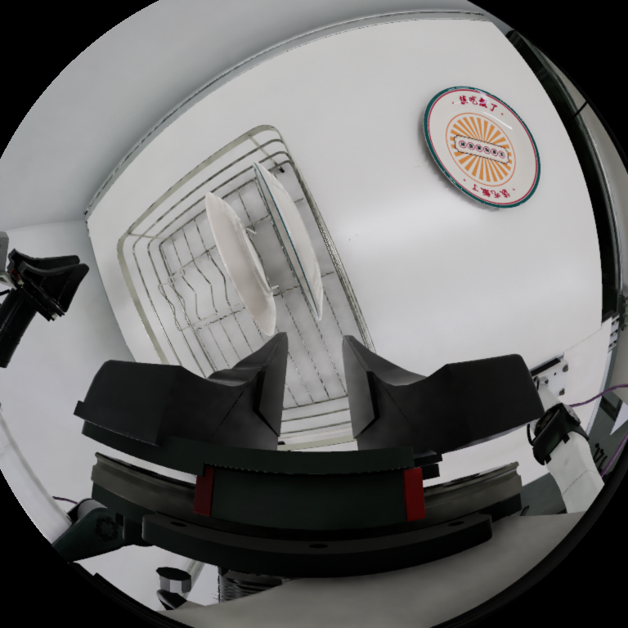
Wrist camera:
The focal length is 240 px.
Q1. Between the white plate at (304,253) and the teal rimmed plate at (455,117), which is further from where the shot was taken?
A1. teal rimmed plate

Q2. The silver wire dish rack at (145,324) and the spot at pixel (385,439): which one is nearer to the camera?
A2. spot at pixel (385,439)

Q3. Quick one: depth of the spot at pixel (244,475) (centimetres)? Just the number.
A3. 2.6

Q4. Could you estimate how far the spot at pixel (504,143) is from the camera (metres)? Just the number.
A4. 0.224

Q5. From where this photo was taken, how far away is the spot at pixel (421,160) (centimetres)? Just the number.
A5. 27.3

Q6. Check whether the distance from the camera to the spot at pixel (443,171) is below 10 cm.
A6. no

